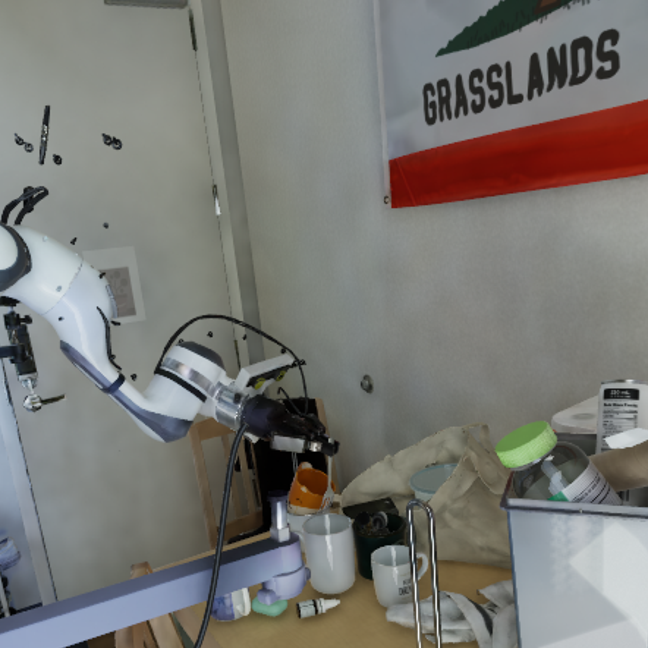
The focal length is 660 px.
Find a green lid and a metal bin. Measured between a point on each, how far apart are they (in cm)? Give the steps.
Green lid: at (527, 447), depth ≈ 63.9 cm
Metal bin: at (565, 601), depth ≈ 65.5 cm
Gap in the image plane ≈ 15.9 cm
Depth gap = 65.5 − 63.9 = 1.6 cm
Total distance = √(gap in the image plane² + depth gap²) = √(15.9² + 1.6²) = 16.0 cm
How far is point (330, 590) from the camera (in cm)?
116.9
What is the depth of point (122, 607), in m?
0.39
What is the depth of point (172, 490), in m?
2.78
